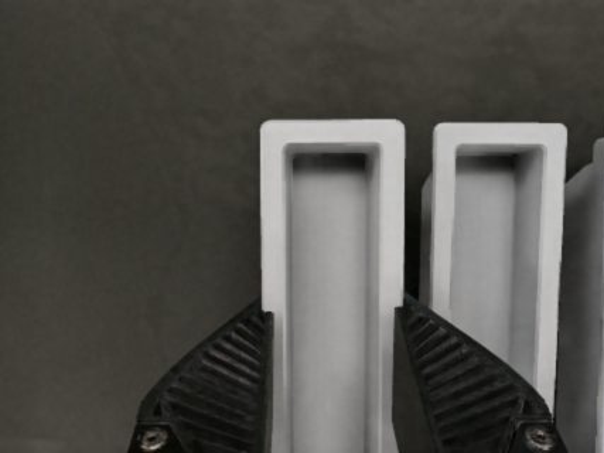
distance the spot at pixel 552,121 and the spot at pixel 178,290
A: 2.1 inches B: 5.2 inches C: 3.3 inches
B
Guess how far the spot at pixel 566,344 is from the lens.
A: 7.7 inches B: 4.9 inches
A
How far into the scene is the spot at pixel 178,341, counting from the camera?
A: 8.0 inches B: 14.9 inches
A
is the camera less than 10 inches away from the spot at pixel 552,121
A: No B: Yes
B
